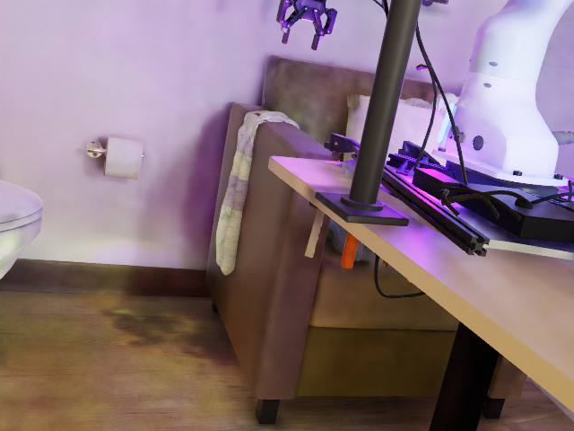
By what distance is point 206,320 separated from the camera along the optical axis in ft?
6.941

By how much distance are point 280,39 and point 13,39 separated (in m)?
0.793

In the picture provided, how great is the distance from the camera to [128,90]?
77.85 inches

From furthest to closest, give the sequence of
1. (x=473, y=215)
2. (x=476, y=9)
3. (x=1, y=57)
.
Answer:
1. (x=476, y=9)
2. (x=1, y=57)
3. (x=473, y=215)

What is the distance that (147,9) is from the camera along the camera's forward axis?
1.918 m

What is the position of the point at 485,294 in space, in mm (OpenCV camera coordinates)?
(187, 74, 621)

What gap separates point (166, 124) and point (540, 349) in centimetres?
168.0

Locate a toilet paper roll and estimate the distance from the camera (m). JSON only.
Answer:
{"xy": [119, 153], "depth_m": 1.915}

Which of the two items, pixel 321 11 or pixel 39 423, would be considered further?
pixel 321 11

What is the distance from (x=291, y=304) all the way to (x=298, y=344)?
10.8 centimetres

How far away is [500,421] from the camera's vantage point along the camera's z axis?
1.846m

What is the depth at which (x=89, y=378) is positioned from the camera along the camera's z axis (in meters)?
1.683

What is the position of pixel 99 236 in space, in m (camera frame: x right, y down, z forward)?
(-0.610, 0.068, 2.099)

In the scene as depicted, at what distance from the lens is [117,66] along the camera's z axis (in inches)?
76.62

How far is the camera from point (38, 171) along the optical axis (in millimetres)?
1976

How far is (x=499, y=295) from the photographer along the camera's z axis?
2.043ft

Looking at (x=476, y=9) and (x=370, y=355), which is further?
(x=476, y=9)

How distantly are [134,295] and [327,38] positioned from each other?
41.95 inches
